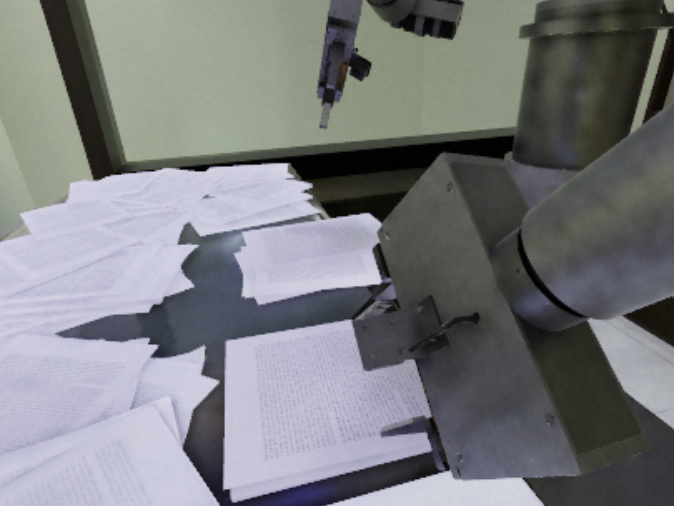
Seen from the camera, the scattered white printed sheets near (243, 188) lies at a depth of 120.7 cm.
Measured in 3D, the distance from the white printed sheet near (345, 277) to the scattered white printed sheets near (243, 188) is 66.0 cm.
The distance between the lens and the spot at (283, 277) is 67.3 cm.
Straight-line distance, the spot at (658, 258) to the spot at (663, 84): 181.2 cm.
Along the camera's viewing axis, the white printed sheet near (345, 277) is 66.6 cm out.
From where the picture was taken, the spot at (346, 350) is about 48.8 cm away.
